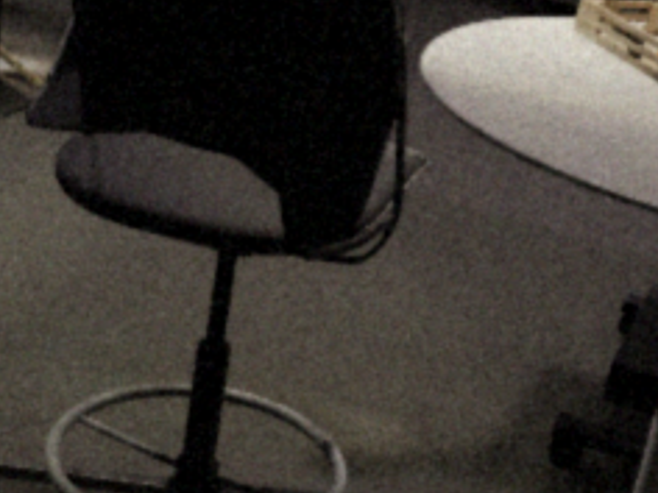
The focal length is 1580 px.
Camera distance of the chair at (174, 29)? Round it. Answer in a sentence. Answer: The depth is 2.2 m.
What's the straight distance from point (112, 204) over to point (291, 330)? Round it. Tell me briefly. Answer: 1.5 m
In terms of distance to the camera, which is greater: point (545, 396) or point (112, 204)? Answer in a sentence. Answer: Point (545, 396) is more distant.
What's the camera depth reading for point (291, 330)? Round it. Answer in a sentence. Answer: It's about 3.7 m away.
dist the chair at (174, 29) to point (416, 486)? Round it. Tell me briefly. Answer: Around 1.3 m, point to point.
